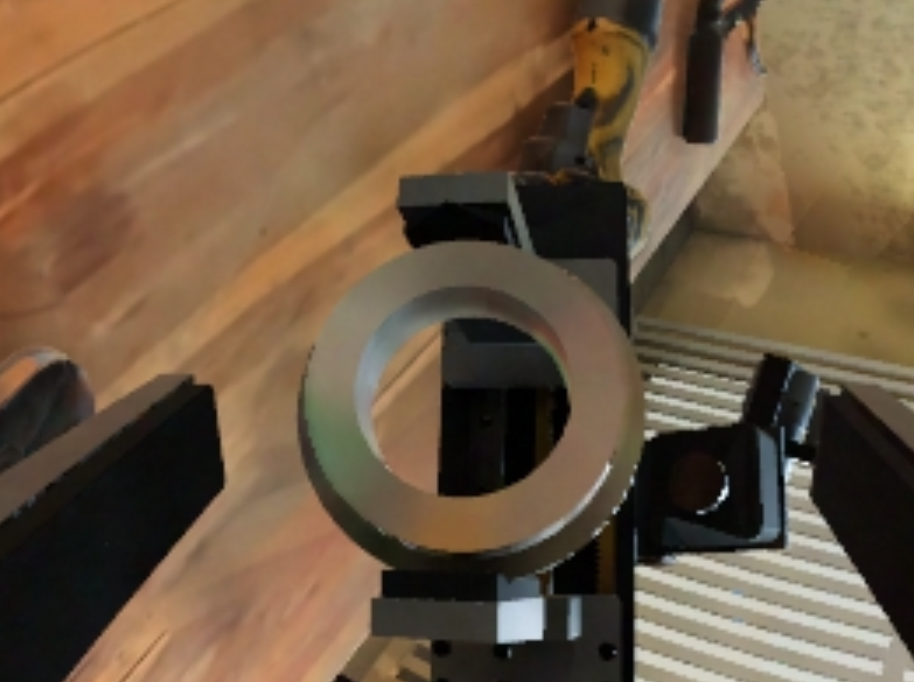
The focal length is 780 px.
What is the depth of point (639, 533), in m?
0.175
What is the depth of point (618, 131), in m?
0.454
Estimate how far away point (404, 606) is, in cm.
7.5
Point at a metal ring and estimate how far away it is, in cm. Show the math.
Position in the image: (341, 428)
Opposite edges: (301, 388), (644, 429)
Span in pixels = √((644 - 301)² + (429 - 388)²) = 345 px
Physical span ≈ 3.8 cm
Distance from the camera = focal length × physical span / span in pixels = 780 × 3.8 / 345 = 8.6 cm
